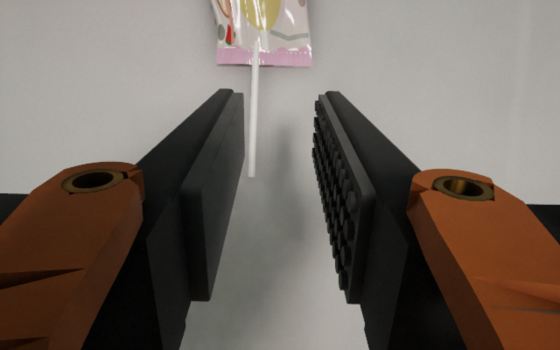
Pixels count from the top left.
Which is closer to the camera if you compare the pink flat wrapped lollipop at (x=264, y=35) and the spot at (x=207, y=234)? the spot at (x=207, y=234)
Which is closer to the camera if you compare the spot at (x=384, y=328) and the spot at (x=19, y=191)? the spot at (x=384, y=328)
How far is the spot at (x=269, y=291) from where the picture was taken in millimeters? 168mm
